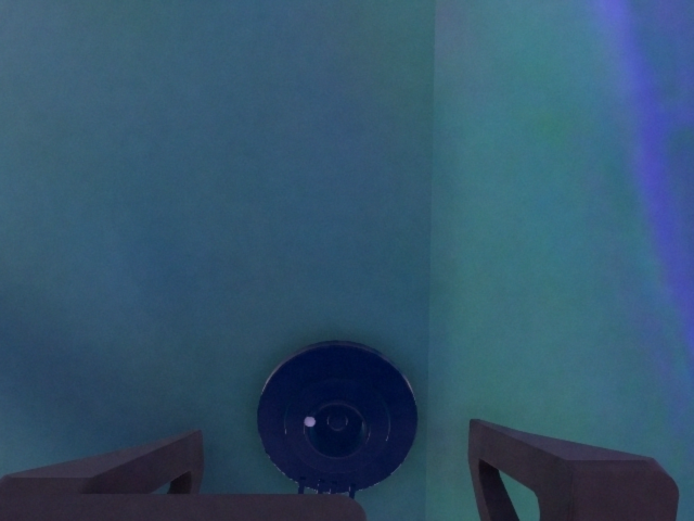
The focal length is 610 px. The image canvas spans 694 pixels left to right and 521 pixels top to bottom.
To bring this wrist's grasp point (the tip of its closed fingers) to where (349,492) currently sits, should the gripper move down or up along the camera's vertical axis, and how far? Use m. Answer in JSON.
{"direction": "down", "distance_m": 0.022}

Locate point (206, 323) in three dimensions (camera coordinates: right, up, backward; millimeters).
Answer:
(-47, -21, -205)

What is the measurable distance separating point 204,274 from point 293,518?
0.112m

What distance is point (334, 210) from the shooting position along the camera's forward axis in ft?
0.644

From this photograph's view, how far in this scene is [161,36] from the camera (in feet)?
0.607

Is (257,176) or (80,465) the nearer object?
(80,465)

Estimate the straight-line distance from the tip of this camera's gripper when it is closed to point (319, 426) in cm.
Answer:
1.9

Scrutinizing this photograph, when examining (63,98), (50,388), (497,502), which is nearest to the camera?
(497,502)

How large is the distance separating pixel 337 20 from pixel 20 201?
11.7cm

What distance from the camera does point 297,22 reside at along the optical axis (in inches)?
7.25

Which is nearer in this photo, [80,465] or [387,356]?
[80,465]

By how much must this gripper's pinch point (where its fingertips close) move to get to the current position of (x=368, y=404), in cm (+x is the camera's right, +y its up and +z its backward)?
(1.0, 1.0, -1.0)

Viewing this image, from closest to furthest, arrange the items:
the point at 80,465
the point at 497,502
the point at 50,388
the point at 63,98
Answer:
the point at 80,465, the point at 497,502, the point at 63,98, the point at 50,388

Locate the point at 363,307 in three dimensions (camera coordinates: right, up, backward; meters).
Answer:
(0.006, -0.016, -0.203)

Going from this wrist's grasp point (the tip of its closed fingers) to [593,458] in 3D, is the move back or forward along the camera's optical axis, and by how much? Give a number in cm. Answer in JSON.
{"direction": "back", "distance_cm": 7.3}

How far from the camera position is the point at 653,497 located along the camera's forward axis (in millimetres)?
112

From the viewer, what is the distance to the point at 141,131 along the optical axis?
19.1 cm

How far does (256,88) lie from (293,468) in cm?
12.7

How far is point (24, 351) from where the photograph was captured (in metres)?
0.207

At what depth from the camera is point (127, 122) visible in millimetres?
191

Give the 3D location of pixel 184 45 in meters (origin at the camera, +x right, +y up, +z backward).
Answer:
(-0.050, 0.066, -0.186)

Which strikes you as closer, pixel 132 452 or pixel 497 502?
pixel 132 452

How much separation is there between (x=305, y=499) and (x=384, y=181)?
0.111 metres

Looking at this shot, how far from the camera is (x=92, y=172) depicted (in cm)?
19.4

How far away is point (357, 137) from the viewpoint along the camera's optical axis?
0.191 m

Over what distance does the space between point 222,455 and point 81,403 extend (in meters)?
0.052

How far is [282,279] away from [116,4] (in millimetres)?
98
